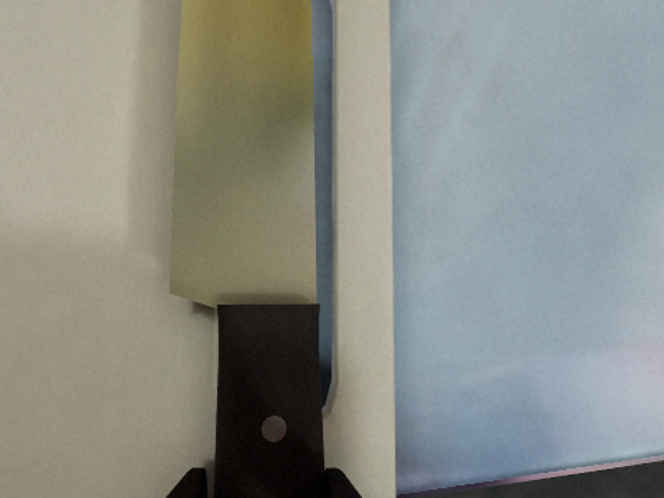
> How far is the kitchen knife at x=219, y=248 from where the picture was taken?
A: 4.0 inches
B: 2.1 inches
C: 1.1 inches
A
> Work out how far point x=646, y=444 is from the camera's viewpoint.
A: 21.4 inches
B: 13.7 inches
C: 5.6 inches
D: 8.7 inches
C
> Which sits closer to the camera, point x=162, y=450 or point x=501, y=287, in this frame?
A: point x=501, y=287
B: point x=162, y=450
B
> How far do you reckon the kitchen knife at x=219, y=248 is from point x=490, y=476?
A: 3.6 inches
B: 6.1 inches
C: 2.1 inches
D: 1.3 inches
A
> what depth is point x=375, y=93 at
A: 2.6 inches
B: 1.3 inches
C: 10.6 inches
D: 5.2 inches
D
